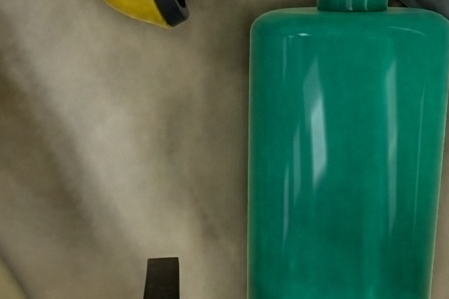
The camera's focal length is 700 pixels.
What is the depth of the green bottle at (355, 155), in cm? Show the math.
True size ≈ 4.5 cm
Endpoints: (248, 154), (442, 157)
Apparent size = √((442 − 248)² + (157 − 154)²) = 194 px
Distance from the camera = focal length × true size ÷ apparent size = 700 × 4.5 ÷ 194 = 16.2 cm
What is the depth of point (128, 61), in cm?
18.1
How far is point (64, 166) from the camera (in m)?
0.188
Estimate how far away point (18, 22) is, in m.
0.178
